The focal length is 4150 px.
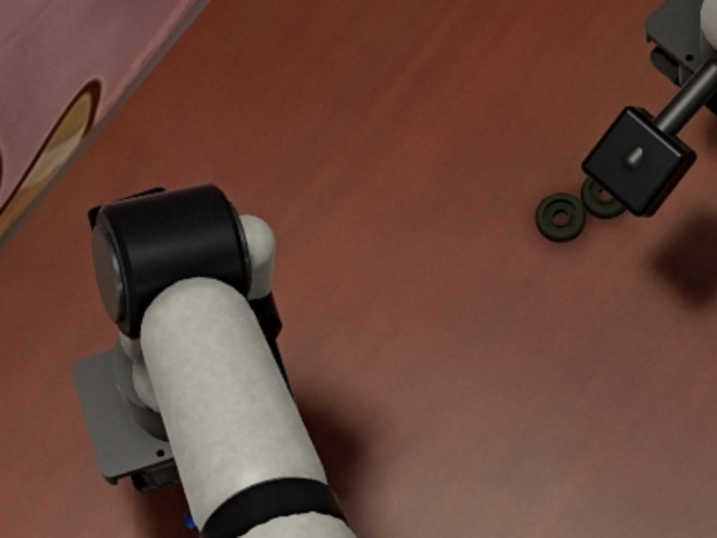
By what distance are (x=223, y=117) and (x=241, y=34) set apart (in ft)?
0.168

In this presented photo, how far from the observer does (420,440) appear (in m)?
2.245

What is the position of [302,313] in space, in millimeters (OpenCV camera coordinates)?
(-30, 24, 2278)

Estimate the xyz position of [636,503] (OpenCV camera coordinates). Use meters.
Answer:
(0.149, 0.126, 2.219)

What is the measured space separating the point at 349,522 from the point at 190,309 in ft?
1.276

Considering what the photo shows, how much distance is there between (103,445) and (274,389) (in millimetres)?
229

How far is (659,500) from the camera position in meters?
2.219

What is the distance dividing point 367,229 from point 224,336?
0.441 meters

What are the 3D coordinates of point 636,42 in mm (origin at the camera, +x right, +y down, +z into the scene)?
(155, -126, 2315)

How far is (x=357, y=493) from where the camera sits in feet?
7.341

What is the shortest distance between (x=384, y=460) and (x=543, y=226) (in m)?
0.157

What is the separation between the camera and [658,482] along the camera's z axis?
222.2cm

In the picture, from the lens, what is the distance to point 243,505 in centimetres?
180.2

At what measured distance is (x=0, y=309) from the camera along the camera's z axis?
2297 mm

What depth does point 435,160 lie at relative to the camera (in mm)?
2303

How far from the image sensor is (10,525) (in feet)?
7.387

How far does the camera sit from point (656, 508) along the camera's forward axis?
2217mm
